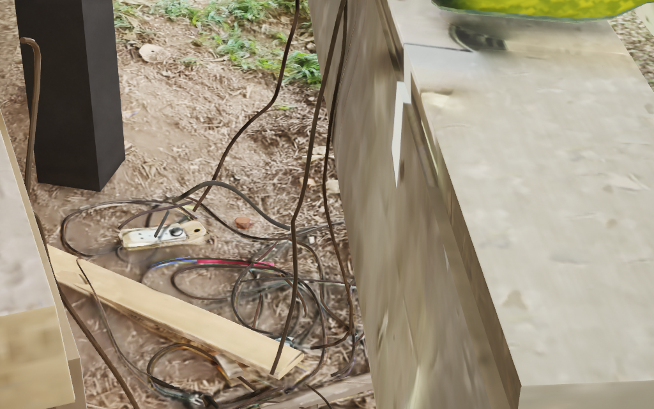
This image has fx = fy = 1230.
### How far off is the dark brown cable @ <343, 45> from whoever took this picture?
191 centimetres

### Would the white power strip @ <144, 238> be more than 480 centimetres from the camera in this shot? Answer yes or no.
No

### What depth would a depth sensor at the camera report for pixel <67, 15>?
235 centimetres

